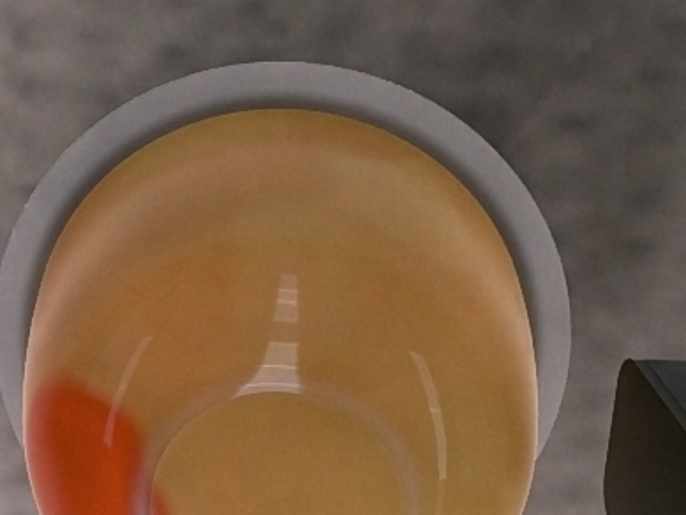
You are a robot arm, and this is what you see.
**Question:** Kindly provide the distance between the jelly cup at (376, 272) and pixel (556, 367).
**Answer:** 5.8 centimeters

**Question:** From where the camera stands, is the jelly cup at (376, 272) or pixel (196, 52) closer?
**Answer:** the jelly cup at (376, 272)

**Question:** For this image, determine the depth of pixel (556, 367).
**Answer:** 18.5 centimeters

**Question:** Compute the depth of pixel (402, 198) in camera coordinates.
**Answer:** 15.0 centimeters

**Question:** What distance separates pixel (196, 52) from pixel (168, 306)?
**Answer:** 5.0 centimeters

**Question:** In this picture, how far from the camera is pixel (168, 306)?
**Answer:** 13.3 centimeters

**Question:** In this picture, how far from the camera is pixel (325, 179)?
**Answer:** 14.7 centimeters

